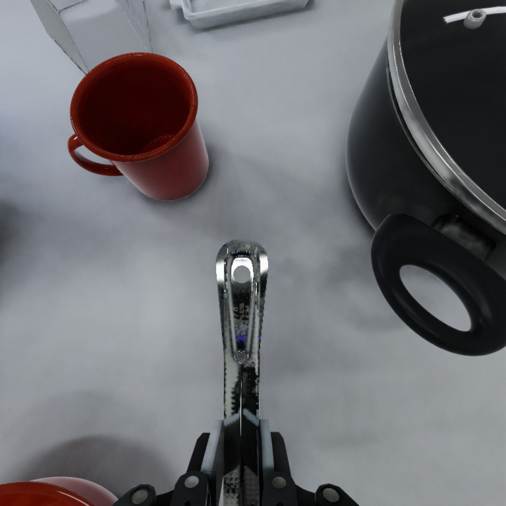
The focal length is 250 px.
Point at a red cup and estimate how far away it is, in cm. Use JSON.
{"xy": [145, 122], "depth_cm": 24.0}
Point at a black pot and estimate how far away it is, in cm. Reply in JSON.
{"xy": [404, 194], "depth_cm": 16.2}
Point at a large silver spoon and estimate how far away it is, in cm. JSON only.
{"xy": [239, 314], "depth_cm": 13.3}
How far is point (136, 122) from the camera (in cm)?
23.4
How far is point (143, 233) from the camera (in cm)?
24.2
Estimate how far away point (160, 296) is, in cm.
22.8
